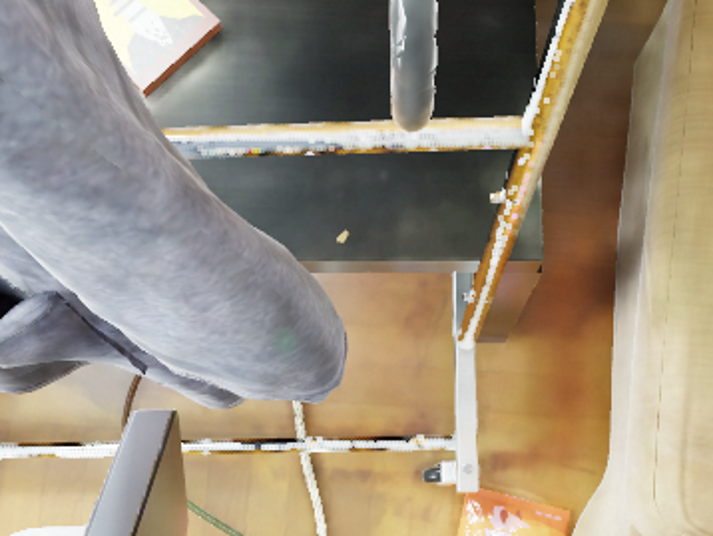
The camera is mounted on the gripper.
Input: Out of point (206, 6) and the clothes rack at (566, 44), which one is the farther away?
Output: point (206, 6)
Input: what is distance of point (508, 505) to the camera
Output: 5.3 feet
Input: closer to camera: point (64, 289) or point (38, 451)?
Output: point (64, 289)
